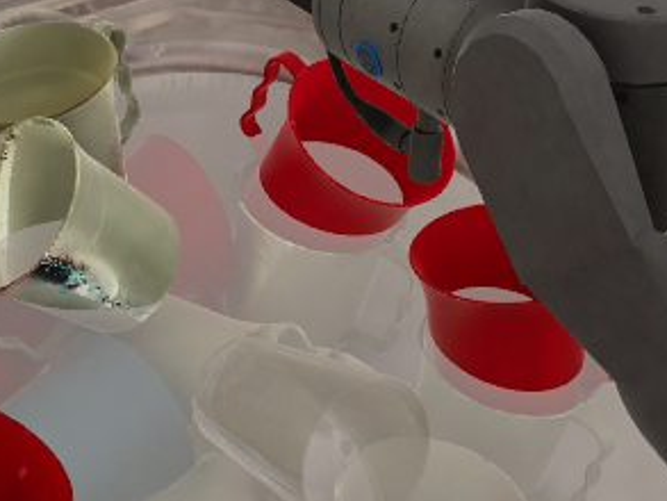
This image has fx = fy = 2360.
| camera distance the spot at pixel (335,190) minus the spot at pixel (663,278) (inches) | 17 |
| camera depth of the tilted green mug @ (126,258) (inches) | 41 |
| measured depth of the spot at pixel (251,48) (inches) | 48 |
| the spot at pixel (28,140) depth estimate (inches) | 42 |
| true distance the spot at pixel (335,190) to the tilted green mug @ (126,258) (inches) | 5 |
| depth to the spot at pixel (463,272) (inches) | 44 |
